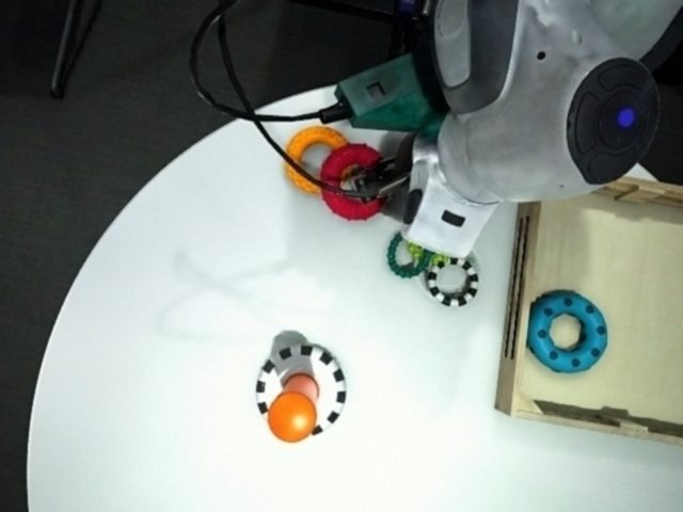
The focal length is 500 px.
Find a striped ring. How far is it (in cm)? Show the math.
Position in the image: (434, 293)
Edge pixels: (428, 282), (477, 282)
Apparent size = 477 - 428 = 49 px
Actual size ~ 5.9 cm
Depth = focal length * actual size / apparent size = 500 * 5.9 / 49 = 60.2 cm
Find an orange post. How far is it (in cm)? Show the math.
Position in the image: (294, 372)
Edge pixels: (260, 411), (342, 370)
Apparent size = sqrt((342 - 260)**2 + (411 - 370)**2) = 92 px
Actual size ~ 10.5 cm
Depth = focal length * actual size / apparent size = 500 * 10.5 / 92 = 57.1 cm
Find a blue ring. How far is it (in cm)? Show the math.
Position in the image: (538, 329)
Edge pixels: (567, 292), (567, 373)
Apparent size = 373 - 292 = 81 px
Actual size ~ 9.6 cm
Depth = focal length * actual size / apparent size = 500 * 9.6 / 81 = 59.3 cm
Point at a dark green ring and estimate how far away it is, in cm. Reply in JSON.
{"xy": [392, 258], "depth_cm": 61.1}
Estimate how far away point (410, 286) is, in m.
0.62
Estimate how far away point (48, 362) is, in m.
0.59
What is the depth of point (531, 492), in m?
0.59
